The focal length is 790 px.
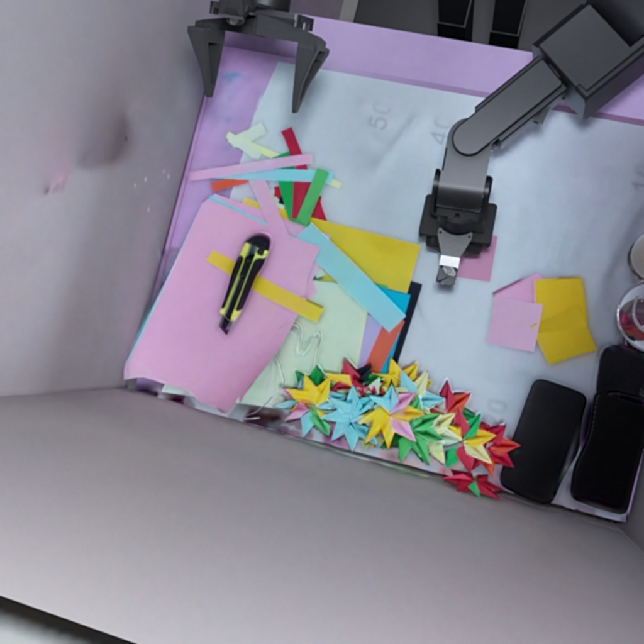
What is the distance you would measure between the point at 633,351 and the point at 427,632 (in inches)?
30.56

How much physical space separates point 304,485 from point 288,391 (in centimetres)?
33.1

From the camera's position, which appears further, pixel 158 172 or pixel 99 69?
pixel 158 172

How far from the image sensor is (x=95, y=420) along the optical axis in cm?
93.1

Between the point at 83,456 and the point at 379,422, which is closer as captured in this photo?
the point at 83,456

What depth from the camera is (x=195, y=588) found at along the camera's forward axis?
1.553ft

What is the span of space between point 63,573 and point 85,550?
0.152 feet

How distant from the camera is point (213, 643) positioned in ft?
1.326

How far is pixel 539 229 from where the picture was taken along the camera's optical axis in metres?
1.200

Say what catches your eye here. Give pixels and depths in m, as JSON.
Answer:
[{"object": "multicoloured star", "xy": [463, 454], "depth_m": 1.169}, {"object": "light blue paper strip", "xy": [363, 287], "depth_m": 1.225}, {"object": "pink paper square", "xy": [504, 324], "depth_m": 1.193}, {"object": "large pink paper sheets", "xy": [192, 327], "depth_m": 1.265}, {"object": "pale green paper scrap", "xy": [244, 137], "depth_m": 1.285}]

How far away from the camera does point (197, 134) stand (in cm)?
131.5

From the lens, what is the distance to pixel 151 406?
115.9 cm

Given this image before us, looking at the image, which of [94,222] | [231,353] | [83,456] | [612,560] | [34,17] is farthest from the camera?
[231,353]

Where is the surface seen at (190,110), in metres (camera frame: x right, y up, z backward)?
(-0.211, 0.341, -1.267)

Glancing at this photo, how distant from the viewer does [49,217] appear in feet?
3.077

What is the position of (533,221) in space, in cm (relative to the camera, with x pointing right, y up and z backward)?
(32.3, 15.4, -120.3)

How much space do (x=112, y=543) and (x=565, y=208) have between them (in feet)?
2.973

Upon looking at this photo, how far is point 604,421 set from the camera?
45.38 inches
